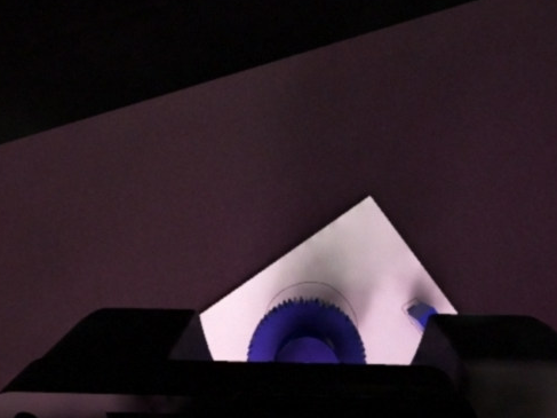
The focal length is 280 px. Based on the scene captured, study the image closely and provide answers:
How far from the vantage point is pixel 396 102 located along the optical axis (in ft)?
0.671

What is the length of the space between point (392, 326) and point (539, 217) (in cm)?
13.0

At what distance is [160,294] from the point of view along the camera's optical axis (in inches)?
8.10

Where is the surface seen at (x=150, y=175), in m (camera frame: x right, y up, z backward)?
(-0.094, 0.026, -0.217)

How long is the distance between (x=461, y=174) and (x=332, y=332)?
14.5 cm

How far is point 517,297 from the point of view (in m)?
0.181

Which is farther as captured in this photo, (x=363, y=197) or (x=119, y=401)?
(x=363, y=197)

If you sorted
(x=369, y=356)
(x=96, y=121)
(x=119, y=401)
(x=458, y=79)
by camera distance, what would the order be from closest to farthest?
(x=119, y=401) < (x=369, y=356) < (x=458, y=79) < (x=96, y=121)

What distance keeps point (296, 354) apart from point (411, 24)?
24.9 cm

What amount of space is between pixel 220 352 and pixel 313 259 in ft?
0.280

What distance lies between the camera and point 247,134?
8.39 inches

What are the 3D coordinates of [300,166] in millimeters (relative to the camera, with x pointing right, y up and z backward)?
(18, 32, -206)

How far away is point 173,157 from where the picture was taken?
0.217 meters

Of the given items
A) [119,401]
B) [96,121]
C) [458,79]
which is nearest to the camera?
[119,401]

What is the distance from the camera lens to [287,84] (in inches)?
8.46

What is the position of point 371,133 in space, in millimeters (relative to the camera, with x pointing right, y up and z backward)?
(71, 58, -204)

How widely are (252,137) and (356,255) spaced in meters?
0.115

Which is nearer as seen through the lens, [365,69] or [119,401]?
[119,401]

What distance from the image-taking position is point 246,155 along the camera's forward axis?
211 mm

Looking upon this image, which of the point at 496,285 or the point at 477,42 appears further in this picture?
the point at 477,42

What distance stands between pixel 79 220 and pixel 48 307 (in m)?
0.062

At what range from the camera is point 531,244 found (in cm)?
18.4

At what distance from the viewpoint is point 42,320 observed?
0.212m
